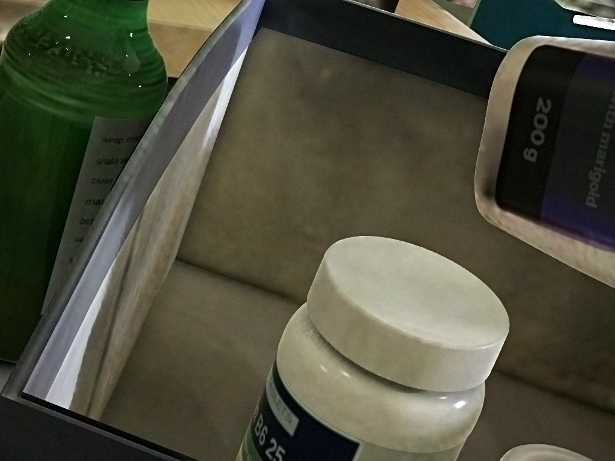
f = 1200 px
The depth of the spot at x=416, y=283 is 0.287 m.
Taking the spot at x=138, y=455 as the reference, the spot at x=92, y=4 is farther away by 0.161 m.
From the lens, the spot at x=468, y=317 is about 0.280 m away.
